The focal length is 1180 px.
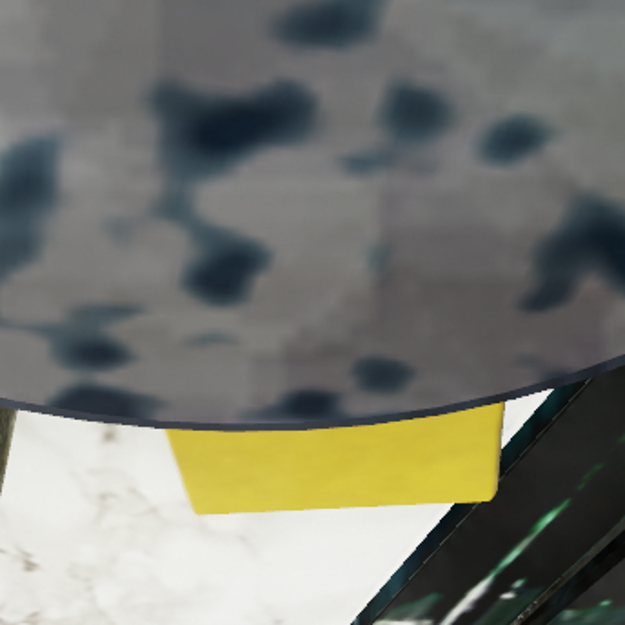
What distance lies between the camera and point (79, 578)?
0.25 metres

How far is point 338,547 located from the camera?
0.795 ft

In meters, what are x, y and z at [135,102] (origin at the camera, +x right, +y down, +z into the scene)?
(-0.007, -0.008, 0.044)

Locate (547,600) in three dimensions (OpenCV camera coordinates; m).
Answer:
(0.059, 0.071, 0.297)

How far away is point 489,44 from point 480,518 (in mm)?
203

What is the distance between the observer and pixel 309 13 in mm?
41

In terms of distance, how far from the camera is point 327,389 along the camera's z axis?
6.2 centimetres

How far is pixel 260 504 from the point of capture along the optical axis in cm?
16.9

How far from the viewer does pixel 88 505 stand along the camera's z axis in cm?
22.4

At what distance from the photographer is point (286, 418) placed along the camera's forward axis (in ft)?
0.21

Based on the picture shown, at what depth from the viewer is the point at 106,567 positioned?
0.25 meters

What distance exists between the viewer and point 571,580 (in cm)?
28.5

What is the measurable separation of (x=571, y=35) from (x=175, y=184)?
17 mm

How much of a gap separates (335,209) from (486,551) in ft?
0.69

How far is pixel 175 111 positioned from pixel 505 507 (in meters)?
0.20

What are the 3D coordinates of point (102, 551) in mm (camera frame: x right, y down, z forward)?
(-41, 47, 242)
